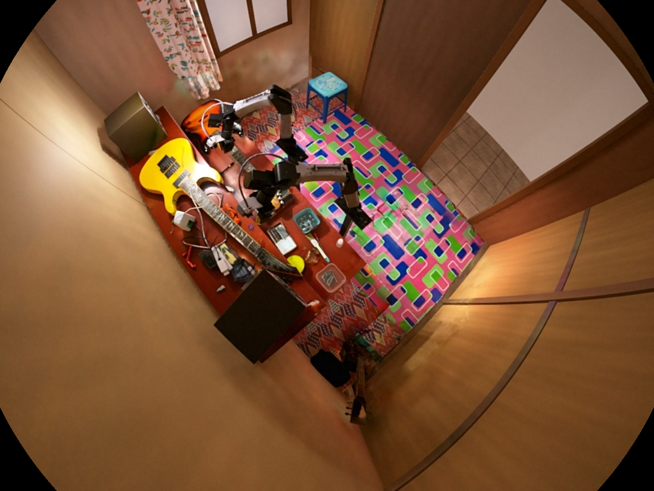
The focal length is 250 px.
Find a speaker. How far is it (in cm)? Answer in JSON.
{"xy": [256, 304], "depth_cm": 65.9}
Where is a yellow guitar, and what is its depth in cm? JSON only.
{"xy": [172, 160], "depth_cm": 96.8}
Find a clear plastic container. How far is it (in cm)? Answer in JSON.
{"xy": [342, 278], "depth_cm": 121.7}
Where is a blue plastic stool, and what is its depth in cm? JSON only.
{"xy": [332, 85], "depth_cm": 201.1}
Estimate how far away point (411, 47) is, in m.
1.327
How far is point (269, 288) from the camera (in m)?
0.670
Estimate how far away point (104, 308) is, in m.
0.362
